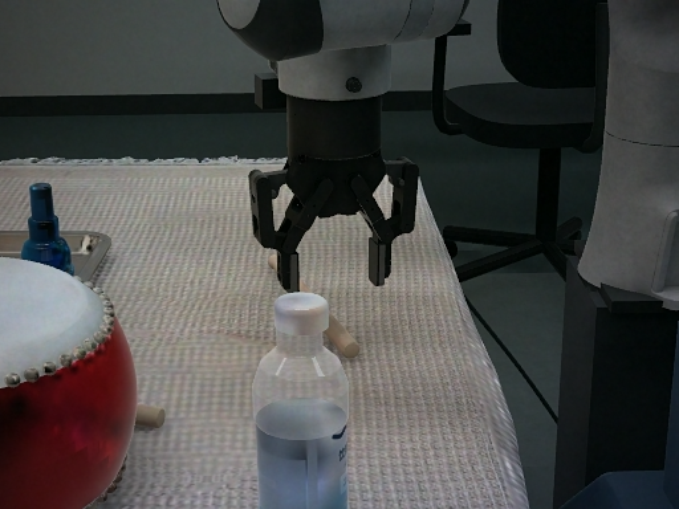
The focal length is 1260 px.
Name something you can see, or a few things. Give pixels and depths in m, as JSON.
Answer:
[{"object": "wooden drumstick", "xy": [346, 342], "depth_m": 1.030}, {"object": "clear water bottle", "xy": [310, 438], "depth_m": 0.706}]

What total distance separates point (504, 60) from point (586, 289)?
5.288 ft

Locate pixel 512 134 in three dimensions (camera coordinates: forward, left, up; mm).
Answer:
(2825, -387, 269)

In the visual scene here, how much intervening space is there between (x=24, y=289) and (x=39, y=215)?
0.493ft

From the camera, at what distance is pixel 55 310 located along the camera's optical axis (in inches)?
31.43

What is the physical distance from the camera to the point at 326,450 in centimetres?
71.3

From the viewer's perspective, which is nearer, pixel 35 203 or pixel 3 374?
pixel 3 374

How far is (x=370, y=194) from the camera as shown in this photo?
3.322 ft

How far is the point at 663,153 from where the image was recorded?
1.117 m

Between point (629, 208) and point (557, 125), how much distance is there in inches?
67.11

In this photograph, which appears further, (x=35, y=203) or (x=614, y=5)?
(x=614, y=5)

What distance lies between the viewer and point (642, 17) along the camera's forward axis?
1126 millimetres

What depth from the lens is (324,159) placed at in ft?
3.270

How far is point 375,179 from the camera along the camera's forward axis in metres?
1.017

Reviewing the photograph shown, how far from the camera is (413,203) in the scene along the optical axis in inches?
40.67

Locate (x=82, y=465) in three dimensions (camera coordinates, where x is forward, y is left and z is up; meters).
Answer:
(0.765, 0.156, -0.128)

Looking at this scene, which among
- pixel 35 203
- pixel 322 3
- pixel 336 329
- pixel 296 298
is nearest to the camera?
pixel 296 298

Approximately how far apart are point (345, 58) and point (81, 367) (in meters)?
0.321
